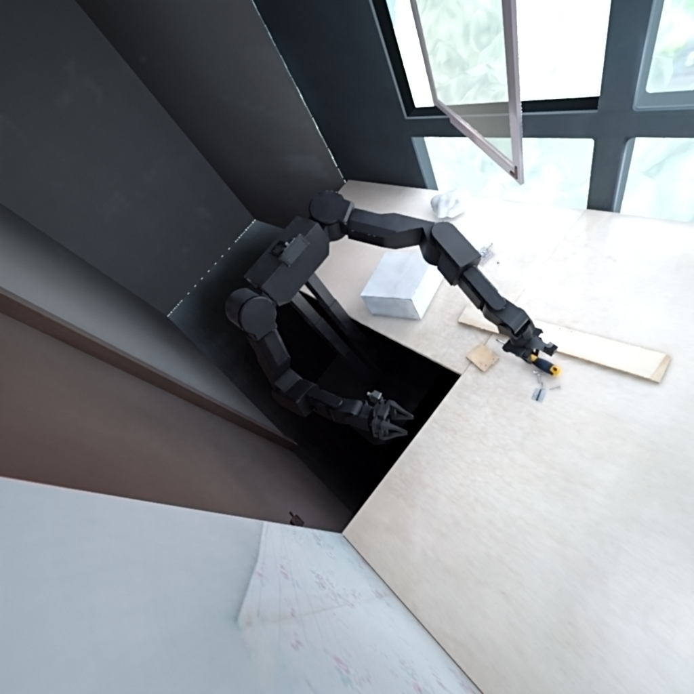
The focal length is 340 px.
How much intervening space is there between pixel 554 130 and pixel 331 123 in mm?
1090

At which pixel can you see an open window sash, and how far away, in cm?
[480, 54], 88.4 cm

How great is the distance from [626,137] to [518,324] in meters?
0.65

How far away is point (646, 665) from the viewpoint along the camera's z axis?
0.67m

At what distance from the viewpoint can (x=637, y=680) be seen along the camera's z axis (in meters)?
0.67

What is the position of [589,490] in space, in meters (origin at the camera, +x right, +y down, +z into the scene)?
(0.595, 0.352, 0.842)

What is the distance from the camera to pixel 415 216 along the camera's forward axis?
1632 millimetres

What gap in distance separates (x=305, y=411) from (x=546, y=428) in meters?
0.74

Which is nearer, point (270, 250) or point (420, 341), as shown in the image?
point (270, 250)

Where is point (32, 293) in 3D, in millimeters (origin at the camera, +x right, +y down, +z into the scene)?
(-1138, -195, 1240)

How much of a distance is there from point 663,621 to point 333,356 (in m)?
1.93

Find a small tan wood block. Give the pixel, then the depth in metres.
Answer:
(480,352), 1.137 metres

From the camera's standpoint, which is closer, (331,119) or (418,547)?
(418,547)

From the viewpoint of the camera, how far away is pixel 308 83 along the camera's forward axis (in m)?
1.62

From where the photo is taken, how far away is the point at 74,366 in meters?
1.01

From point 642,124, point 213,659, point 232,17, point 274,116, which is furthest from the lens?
point 274,116

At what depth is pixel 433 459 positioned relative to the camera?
3.412ft

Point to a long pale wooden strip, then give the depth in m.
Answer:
(644,369), 0.906 m

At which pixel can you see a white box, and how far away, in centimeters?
(415, 282), 125.0 centimeters

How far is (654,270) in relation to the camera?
103.4cm

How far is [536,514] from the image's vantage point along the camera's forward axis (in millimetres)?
864

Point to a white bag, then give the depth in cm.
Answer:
(440, 205), 150.8 cm
